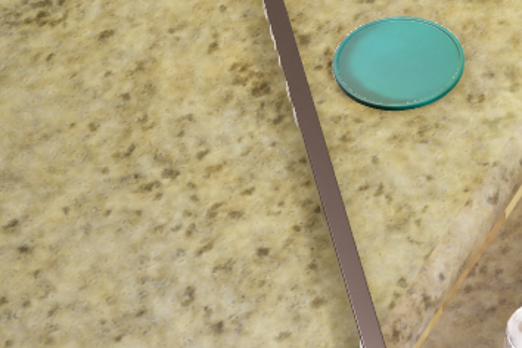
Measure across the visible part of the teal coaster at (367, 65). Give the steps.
True size ≈ 9.2 cm
Edge pixels: (332, 63), (464, 63)
Size in pixels = 464 − 332 = 132 px
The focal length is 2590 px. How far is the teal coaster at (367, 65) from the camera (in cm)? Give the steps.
Depth = focal length × true size / size in pixels = 2590 × 9.2 / 132 = 180.5 cm
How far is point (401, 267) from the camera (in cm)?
166.3
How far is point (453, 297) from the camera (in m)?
1.862
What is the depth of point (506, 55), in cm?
179.9
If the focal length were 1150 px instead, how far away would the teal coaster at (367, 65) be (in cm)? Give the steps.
Depth = focal length × true size / size in pixels = 1150 × 9.2 / 132 = 80.2 cm
